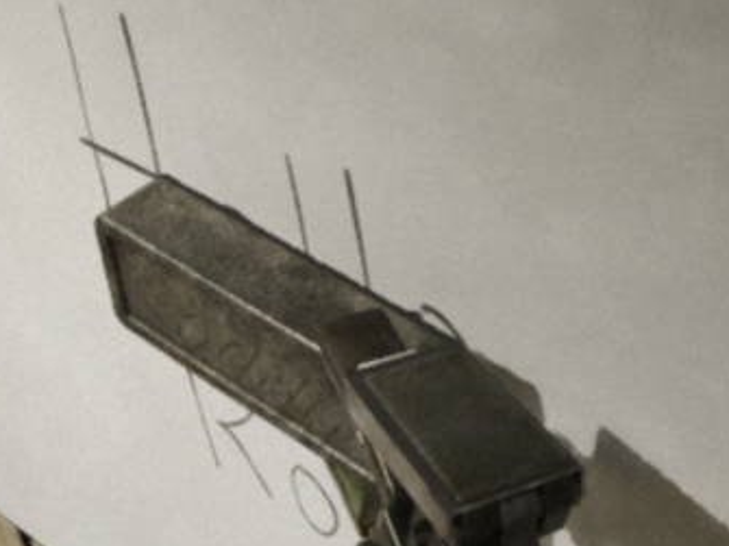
Camera distance of the rectangular block seen at x=257, y=303?
Answer: 33.4 centimetres
The point at x=92, y=464 or the point at x=314, y=444: which one is farther away from the camera?
Answer: The point at x=92, y=464
The point at x=31, y=333 or the point at x=458, y=286, which one's closer?
Answer: The point at x=458, y=286
How far back from the lens is the point at x=338, y=51?
Answer: 33.0 centimetres
i need the depth for the point at x=651, y=238
Answer: 29.0 centimetres
What's the z-distance of the point at x=312, y=233 from the camera?
Answer: 38.9 centimetres
Tell me the distance between the rectangular block seen at x=257, y=303 and the point at x=312, y=233.
Answer: 6.0 centimetres
